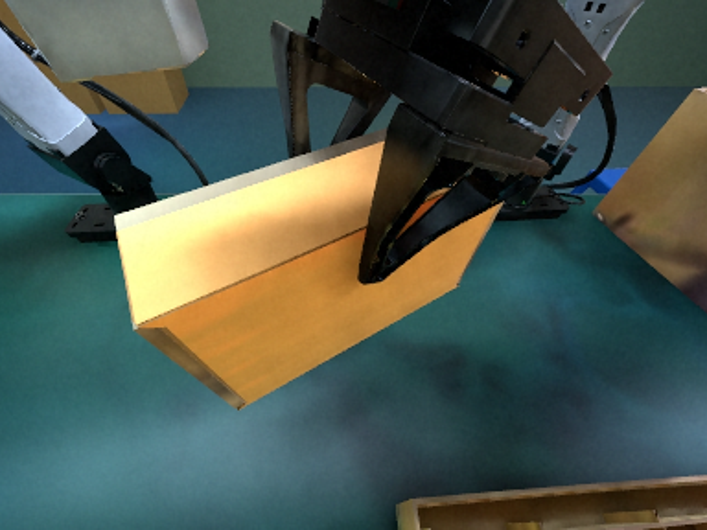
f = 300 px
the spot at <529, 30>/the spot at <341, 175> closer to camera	the spot at <529, 30>
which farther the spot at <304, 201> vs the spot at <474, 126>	the spot at <304, 201>
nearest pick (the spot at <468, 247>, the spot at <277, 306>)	the spot at <277, 306>
